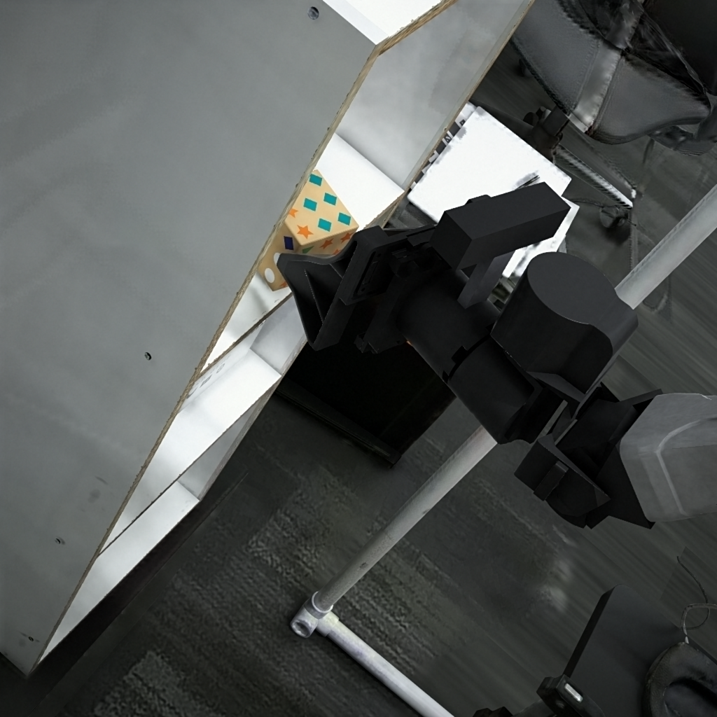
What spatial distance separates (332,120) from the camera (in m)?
0.53

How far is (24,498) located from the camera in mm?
934

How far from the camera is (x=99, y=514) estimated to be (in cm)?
87.9

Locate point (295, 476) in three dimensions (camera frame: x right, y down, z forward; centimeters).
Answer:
(-12.0, 22.5, 204.4)

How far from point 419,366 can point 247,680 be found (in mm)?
631

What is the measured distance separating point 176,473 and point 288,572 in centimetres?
94.7

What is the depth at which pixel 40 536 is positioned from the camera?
3.142 feet

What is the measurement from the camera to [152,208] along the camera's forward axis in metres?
0.64

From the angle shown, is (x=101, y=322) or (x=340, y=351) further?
(x=340, y=351)

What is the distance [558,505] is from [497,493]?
1.61m

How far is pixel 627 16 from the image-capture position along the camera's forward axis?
2.50 m

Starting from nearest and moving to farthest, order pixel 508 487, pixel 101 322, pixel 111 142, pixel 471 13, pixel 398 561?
pixel 111 142 < pixel 101 322 < pixel 471 13 < pixel 398 561 < pixel 508 487

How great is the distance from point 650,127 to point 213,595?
138.4 centimetres

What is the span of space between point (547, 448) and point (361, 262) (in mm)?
157

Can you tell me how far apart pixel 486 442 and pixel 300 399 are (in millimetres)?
708

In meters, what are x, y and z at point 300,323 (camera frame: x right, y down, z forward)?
(-0.058, -0.035, 1.075)

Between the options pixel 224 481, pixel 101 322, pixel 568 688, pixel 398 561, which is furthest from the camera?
pixel 398 561

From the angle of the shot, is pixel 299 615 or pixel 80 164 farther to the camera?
pixel 299 615

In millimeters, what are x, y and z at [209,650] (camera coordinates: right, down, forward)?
(-248, 486, 1781)

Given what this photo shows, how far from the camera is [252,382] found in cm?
111.5

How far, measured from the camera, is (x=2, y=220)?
2.377ft

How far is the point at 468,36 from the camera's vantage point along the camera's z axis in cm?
80.4

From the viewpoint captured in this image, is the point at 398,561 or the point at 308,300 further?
the point at 398,561
